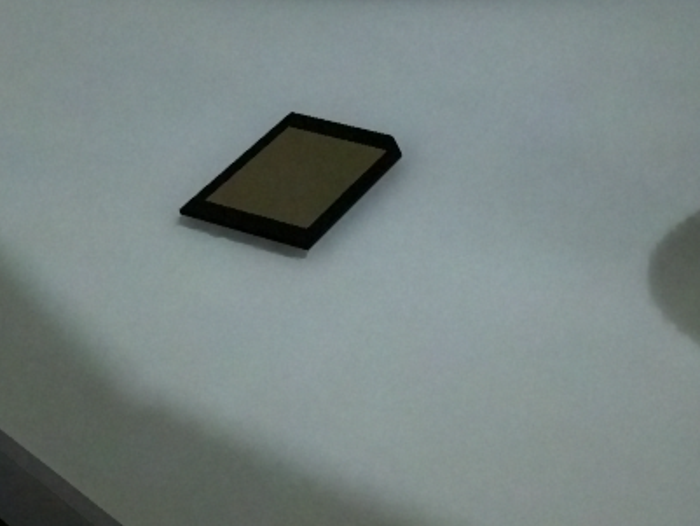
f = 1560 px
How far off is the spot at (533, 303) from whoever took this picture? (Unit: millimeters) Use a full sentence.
From the viewpoint of this photo, the spot at (533, 303) is 226 mm away.
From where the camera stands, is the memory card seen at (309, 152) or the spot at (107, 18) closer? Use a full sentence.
In this photo, of the memory card seen at (309, 152) and the spot at (107, 18), the one closer to the camera is the memory card seen at (309, 152).
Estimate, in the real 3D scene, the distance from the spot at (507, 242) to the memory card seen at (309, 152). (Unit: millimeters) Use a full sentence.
The distance of the spot at (507, 242) from the memory card seen at (309, 152) is about 40 mm.
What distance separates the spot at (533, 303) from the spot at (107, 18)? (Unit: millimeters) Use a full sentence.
The direct distance between the spot at (533, 303) and the spot at (107, 18) works out to 125 mm.
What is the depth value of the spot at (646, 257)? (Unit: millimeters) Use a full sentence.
From the look of it, the spot at (646, 257) is 232 mm from the camera.
